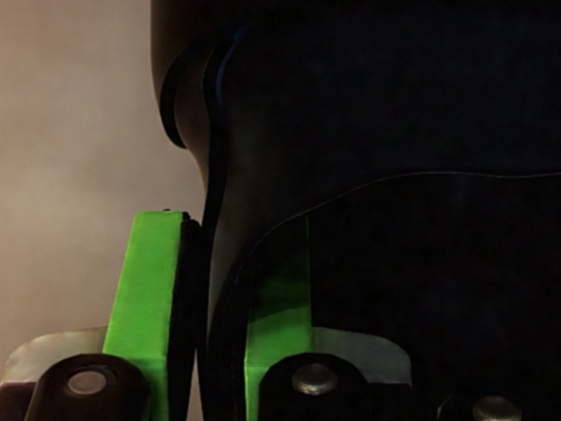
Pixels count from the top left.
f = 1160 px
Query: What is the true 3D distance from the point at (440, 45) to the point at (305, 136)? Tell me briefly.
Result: About 1.5 centimeters apart.
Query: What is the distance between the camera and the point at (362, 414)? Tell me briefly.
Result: Somewhere near 11.7 centimeters.
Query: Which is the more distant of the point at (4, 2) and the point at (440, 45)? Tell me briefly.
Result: That would be the point at (4, 2).
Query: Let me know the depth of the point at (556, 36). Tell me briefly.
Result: Around 10.3 centimeters.
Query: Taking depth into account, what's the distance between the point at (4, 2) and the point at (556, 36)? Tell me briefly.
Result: Somewhere around 14.8 centimeters.
